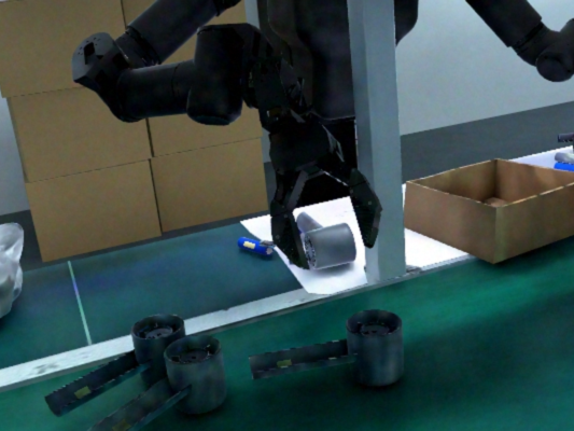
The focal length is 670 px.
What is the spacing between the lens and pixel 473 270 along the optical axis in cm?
97.1

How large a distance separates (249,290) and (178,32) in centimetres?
46.6

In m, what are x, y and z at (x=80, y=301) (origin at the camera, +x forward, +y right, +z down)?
(0.985, -0.308, 0.127)

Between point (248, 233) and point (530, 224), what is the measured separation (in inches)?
18.63

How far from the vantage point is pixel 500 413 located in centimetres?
66.1

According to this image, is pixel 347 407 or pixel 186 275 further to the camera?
pixel 186 275

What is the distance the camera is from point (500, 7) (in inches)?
52.23

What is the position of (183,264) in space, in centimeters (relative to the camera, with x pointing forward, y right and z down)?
(108.2, -16.8, 8.0)

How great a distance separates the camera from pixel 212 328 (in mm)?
866

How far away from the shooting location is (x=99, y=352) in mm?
832

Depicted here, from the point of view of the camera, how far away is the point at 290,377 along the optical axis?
0.754m

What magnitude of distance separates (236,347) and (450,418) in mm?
282

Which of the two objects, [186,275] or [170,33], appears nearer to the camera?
[186,275]

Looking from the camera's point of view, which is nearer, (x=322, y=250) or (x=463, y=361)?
(x=463, y=361)

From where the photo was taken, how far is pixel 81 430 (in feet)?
2.284

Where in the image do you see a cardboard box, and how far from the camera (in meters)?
(542, 197), 0.980 meters

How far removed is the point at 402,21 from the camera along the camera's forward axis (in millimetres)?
1278

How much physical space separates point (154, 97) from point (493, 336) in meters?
0.560
